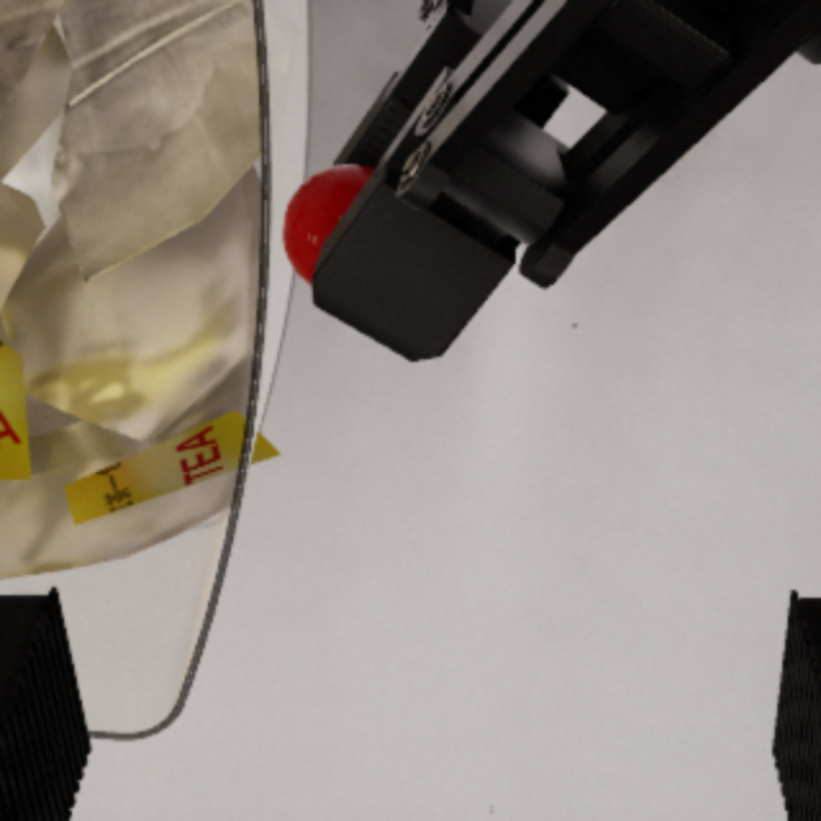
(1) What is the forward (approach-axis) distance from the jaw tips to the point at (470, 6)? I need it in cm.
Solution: 9.5
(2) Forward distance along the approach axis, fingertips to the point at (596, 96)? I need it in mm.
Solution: 55
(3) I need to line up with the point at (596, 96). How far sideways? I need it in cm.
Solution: right 1.6
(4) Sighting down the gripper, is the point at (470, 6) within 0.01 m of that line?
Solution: nope
